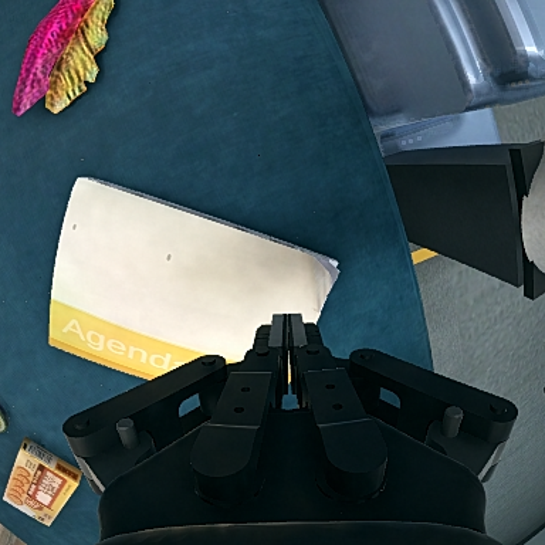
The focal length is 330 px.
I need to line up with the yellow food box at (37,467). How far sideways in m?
0.268m left, approximately.

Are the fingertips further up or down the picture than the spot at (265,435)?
In the picture, the fingertips appear further up.

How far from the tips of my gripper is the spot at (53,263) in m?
About 0.202m.

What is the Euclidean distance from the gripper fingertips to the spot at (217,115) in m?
My estimate: 0.164m.

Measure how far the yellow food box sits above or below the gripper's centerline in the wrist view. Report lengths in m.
You need 0.198m down.

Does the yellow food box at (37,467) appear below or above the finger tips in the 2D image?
The yellow food box at (37,467) appears below the finger tips in the 2D image.

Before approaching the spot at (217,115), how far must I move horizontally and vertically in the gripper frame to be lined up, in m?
Go 0.049m left and 0.122m up.

